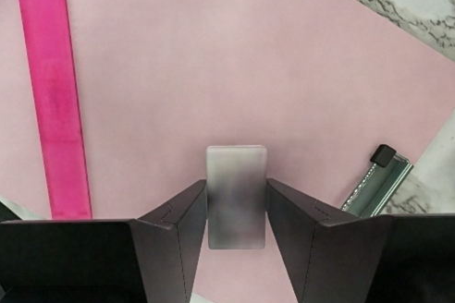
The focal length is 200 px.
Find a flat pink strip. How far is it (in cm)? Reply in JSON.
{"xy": [43, 20], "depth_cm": 12.5}
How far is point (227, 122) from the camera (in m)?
0.135
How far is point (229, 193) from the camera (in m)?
0.102
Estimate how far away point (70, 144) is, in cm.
13.7
